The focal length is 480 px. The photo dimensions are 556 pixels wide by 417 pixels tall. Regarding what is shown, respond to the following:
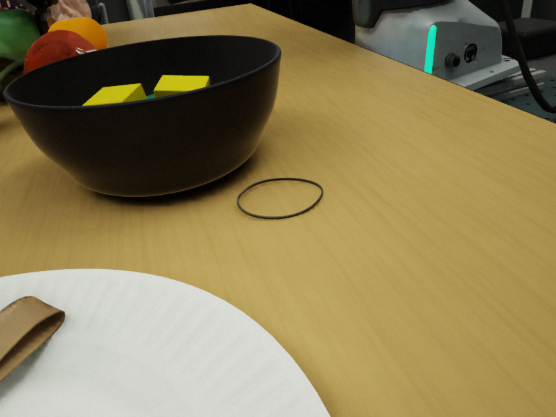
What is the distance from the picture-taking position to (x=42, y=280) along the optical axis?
19.2 centimetres

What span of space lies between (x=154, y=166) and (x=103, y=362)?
0.385 feet

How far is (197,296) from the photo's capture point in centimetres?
17.3

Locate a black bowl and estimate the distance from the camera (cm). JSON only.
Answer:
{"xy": [54, 116], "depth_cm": 23.5}

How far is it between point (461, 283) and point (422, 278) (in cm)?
1.5

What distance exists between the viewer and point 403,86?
0.433m

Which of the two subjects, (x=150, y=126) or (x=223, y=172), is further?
(x=223, y=172)

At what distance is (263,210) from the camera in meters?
0.263

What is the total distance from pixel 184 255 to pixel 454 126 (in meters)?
0.220

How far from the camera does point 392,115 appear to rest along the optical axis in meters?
0.373

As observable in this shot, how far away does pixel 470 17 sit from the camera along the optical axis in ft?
1.897

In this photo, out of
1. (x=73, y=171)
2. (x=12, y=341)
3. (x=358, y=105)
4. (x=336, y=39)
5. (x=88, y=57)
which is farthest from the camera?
(x=336, y=39)

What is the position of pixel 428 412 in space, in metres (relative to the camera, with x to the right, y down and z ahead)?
(0.046, 0.063, 0.148)

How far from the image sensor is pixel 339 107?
401 millimetres

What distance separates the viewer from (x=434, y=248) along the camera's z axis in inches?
8.65

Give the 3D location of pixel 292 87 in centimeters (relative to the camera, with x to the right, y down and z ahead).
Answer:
(1.5, -11.8, 46.4)

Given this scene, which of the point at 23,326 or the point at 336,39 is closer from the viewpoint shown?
the point at 23,326

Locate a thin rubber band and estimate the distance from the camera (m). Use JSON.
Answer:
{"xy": [270, 217], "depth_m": 0.253}

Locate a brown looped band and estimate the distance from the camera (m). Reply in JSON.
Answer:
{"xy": [13, 331], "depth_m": 0.164}

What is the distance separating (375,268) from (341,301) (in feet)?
0.088
